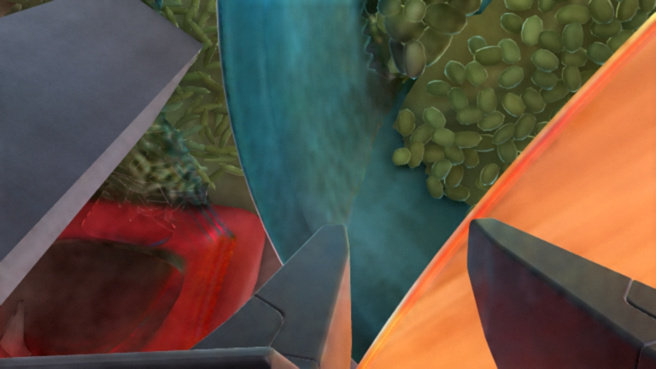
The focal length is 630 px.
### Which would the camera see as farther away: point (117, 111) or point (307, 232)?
Point (117, 111).

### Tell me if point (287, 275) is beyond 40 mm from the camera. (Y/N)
Y.

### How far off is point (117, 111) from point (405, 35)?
340 mm.

